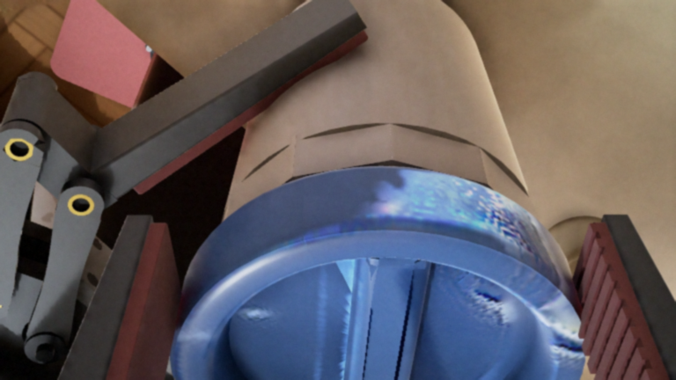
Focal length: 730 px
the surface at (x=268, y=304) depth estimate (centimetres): 15
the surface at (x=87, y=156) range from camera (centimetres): 18
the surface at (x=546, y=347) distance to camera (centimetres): 15
